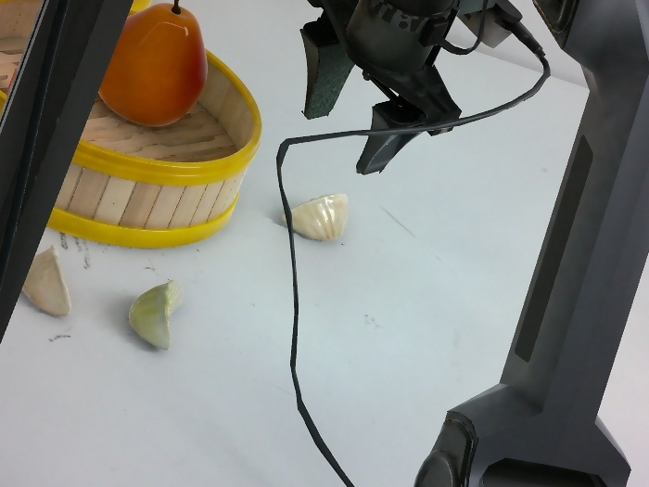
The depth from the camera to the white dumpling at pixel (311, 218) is 1.45 metres.
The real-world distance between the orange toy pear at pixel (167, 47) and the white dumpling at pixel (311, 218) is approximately 0.16 metres.
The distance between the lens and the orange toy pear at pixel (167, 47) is 1.40 metres.
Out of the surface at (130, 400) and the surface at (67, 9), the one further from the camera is the surface at (130, 400).
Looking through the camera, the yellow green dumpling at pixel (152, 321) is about 1.27 metres away.
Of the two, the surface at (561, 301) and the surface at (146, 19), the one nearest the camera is the surface at (561, 301).
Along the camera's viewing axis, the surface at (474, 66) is 1.83 metres out.
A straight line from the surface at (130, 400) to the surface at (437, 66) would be 0.66 metres long.
